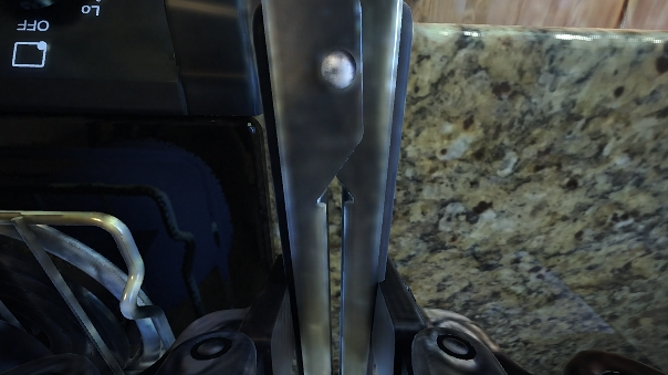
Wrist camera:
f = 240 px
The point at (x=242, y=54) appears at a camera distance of 0.10 m.
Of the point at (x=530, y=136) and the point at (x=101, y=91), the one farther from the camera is the point at (x=530, y=136).
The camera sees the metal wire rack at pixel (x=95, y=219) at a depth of 0.11 m.
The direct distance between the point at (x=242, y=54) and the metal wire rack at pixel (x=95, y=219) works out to 0.10 m.
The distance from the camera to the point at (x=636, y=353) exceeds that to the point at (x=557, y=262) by 0.04 m.
